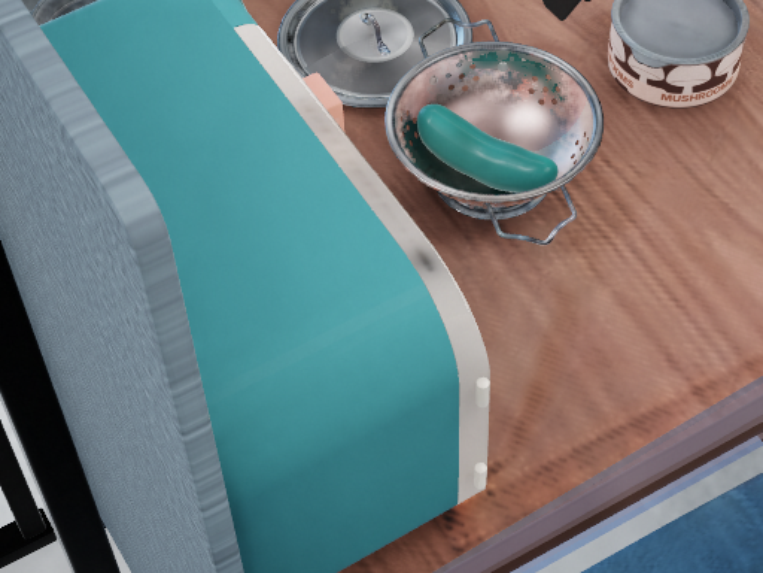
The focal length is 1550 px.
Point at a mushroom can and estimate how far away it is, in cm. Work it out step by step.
Position in the image: (717, 78)
Opposite edges: (608, 58), (735, 79)
Size in the image = sqrt((735 - 608)**2 + (79 - 58)**2) = 129 px
Real size ~ 6.3 cm
Depth = focal length * real size / size in the image = 1550 * 6.3 / 129 = 75.7 cm
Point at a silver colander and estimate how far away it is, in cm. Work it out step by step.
Position in the image: (520, 123)
Opposite edges: (454, 209), (539, 49)
Size in the image = sqrt((539 - 454)**2 + (209 - 49)**2) = 181 px
Real size ~ 8.6 cm
Depth = focal length * real size / size in the image = 1550 * 8.6 / 181 = 73.6 cm
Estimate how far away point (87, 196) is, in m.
0.360
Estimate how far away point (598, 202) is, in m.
0.730
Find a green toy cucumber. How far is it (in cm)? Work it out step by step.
Position in the image: (504, 170)
Opposite edges: (471, 177), (491, 137)
Size in the image = sqrt((491 - 471)**2 + (177 - 137)**2) = 45 px
Real size ~ 2.0 cm
Depth = focal length * real size / size in the image = 1550 * 2.0 / 45 = 68.9 cm
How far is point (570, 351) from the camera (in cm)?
67.9
